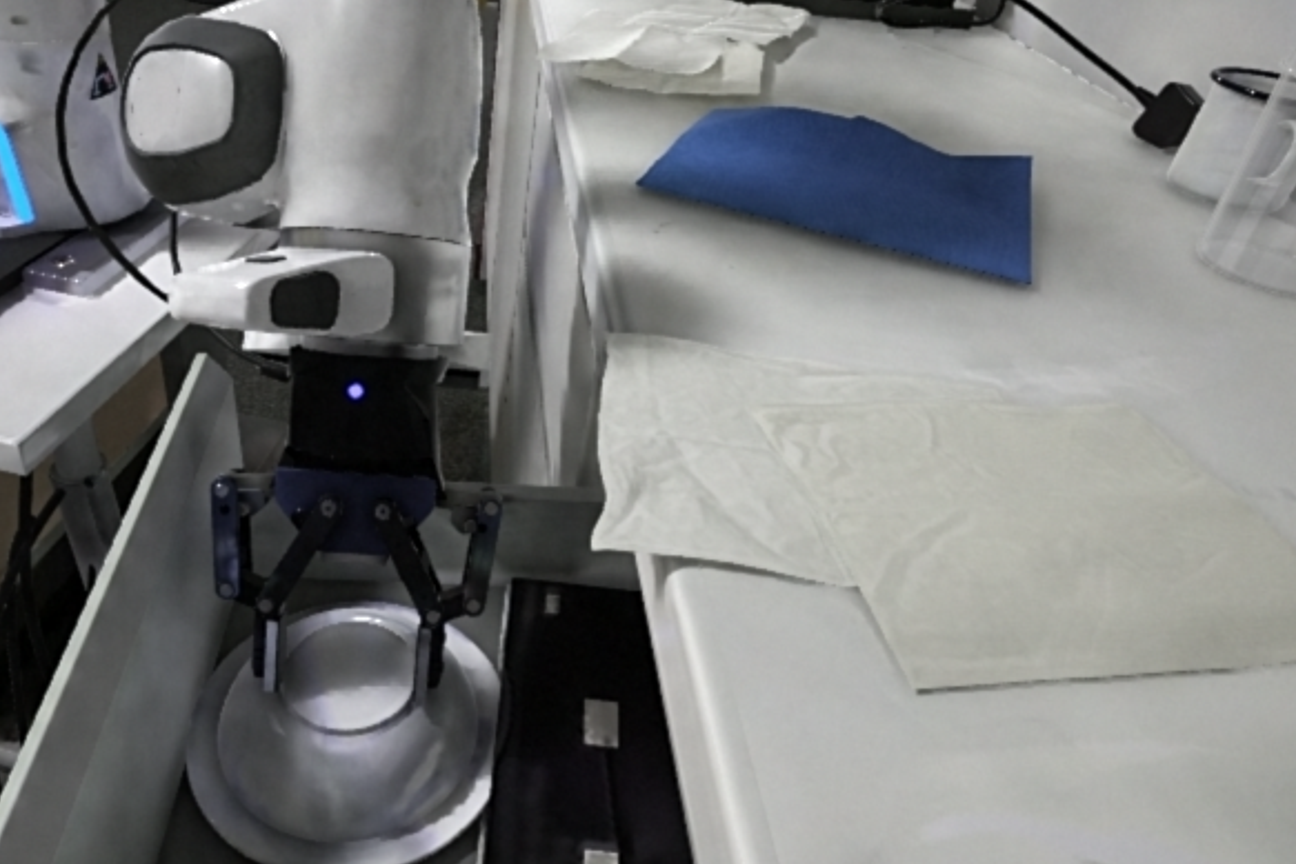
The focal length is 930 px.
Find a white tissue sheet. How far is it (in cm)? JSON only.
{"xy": [1130, 551], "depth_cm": 35.9}
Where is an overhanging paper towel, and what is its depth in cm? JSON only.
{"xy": [676, 460], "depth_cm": 38.3}
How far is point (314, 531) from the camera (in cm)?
42.9
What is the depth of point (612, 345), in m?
0.45
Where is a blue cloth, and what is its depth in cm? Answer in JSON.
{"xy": [925, 189], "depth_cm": 65.6}
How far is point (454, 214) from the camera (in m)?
0.41
